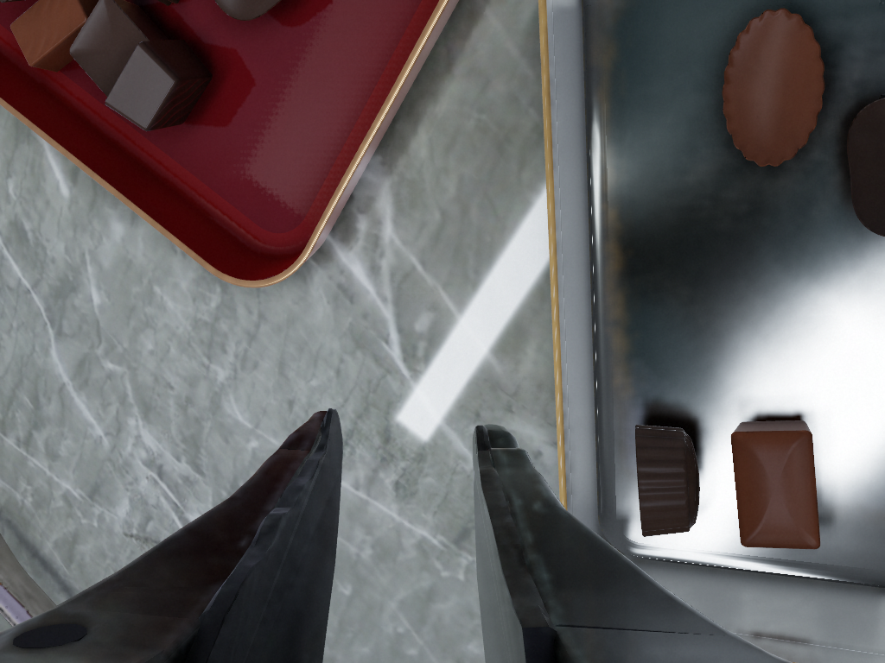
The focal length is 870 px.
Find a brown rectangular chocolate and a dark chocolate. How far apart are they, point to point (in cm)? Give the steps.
Brown rectangular chocolate: pixel (773, 491), depth ≈ 25.1 cm
Dark chocolate: pixel (670, 486), depth ≈ 25.3 cm
Offset in the image plane ≈ 2.9 cm
Depth offset = 25.3 − 25.1 = 0.2 cm
Distance = √(offset in the image plane² + depth offset²) = √(2.9² + 0.2²) = 2.9 cm
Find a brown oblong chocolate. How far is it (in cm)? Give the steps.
Location: (778, 97)
Edge pixels: (773, 10), (773, 165)
Size in the image = 165 − 10 = 155 px
True size ≈ 3.8 cm
Distance = focal length × true size / size in the image = 870 × 3.8 / 155 = 21.3 cm
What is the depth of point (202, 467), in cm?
34.9
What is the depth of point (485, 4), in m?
0.262
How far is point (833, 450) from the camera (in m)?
0.253
